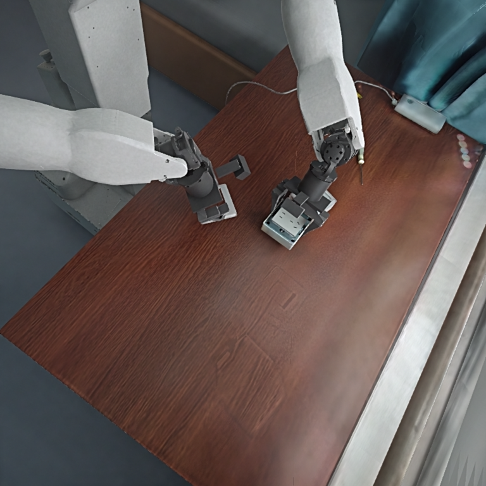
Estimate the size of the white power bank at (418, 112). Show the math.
Actual size ≈ 14.9 cm
Endpoints: (398, 101), (442, 126)
Size in the image = √((442 - 398)² + (126 - 101)²) = 51 px
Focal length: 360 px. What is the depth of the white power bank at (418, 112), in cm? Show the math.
Distance = focal length × actual size / size in the image = 360 × 14.9 / 51 = 105.2 cm
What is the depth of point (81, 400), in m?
1.336
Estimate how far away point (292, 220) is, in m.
0.823
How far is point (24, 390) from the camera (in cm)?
132.5
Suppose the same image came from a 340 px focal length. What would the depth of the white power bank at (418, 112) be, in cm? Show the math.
Distance = focal length × actual size / size in the image = 340 × 14.9 / 51 = 99.3 cm
